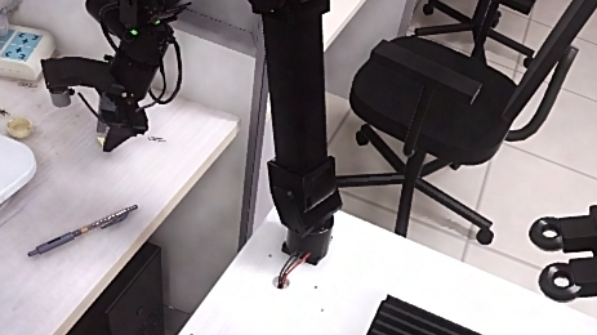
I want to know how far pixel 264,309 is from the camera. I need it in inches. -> 30.1in
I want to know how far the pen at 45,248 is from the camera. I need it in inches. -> 31.8in
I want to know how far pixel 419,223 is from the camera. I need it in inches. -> 78.2in
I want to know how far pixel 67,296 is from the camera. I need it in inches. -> 30.3in
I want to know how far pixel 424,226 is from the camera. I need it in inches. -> 77.9in
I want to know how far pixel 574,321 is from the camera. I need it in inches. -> 31.5in
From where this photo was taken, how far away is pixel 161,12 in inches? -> 31.0in
